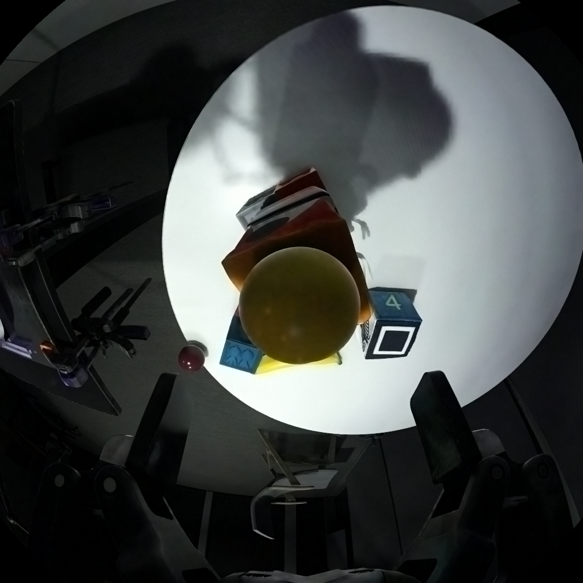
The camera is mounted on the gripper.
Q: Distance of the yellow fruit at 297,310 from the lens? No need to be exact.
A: 10 cm
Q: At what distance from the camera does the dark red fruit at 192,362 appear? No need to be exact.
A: 43 cm
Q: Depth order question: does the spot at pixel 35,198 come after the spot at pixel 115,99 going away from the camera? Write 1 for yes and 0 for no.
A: 1
